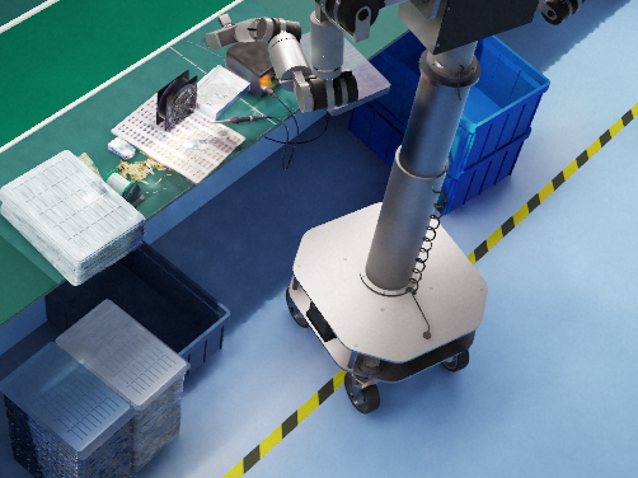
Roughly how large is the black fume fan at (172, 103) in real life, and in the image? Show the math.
Real span ≈ 15.3 cm
Edge pixels: (156, 115), (196, 86)
Span in the image = √((196 − 156)² + (115 − 86)²) = 49 px
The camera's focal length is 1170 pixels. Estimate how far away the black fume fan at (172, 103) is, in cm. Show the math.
Depth = focal length × real span ÷ span in the image = 1170 × 15.3 ÷ 49 = 365.3 cm
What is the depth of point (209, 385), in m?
3.963
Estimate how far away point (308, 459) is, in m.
3.844
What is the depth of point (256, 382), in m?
3.995
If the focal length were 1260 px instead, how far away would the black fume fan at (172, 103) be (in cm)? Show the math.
Depth = focal length × real span ÷ span in the image = 1260 × 15.3 ÷ 49 = 393.4 cm
